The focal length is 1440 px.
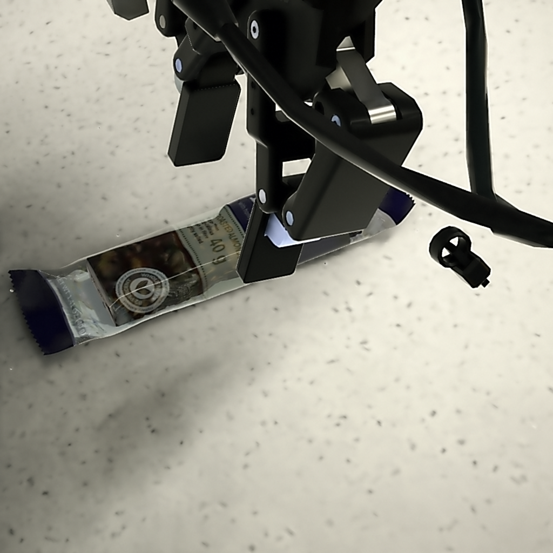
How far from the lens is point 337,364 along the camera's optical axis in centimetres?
54.8

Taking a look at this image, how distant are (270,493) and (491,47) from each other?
0.836 feet

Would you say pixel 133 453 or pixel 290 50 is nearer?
pixel 290 50

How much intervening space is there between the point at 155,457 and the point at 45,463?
0.04 metres

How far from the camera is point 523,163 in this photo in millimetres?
614

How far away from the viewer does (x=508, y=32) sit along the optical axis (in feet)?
2.18

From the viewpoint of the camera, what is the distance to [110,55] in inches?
25.78

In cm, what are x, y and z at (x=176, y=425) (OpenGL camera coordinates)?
(-3.7, -5.5, -53.1)

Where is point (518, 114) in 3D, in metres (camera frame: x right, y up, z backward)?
(0.106, 0.071, -0.632)

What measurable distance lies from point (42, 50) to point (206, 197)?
118 millimetres

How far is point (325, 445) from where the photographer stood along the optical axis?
52.6cm

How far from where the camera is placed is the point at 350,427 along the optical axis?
531 millimetres

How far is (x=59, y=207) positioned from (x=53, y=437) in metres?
0.11

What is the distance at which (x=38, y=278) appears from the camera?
0.56 m

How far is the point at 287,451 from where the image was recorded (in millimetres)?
524

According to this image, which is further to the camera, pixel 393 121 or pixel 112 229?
pixel 112 229

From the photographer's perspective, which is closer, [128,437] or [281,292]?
[128,437]
